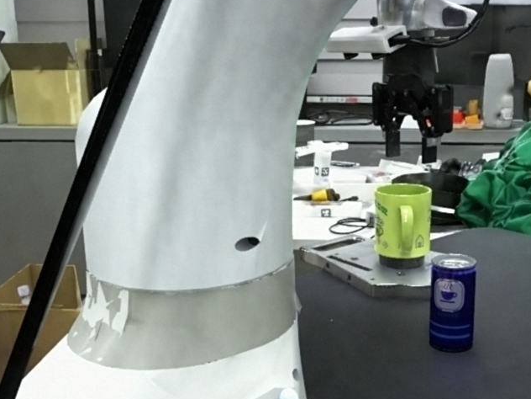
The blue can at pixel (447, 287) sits 32 inches from the camera.
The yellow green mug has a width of 3 inches.
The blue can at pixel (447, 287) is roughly 2 inches across.
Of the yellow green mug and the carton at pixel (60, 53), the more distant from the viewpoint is the carton.
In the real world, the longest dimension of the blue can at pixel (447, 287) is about 5 inches.
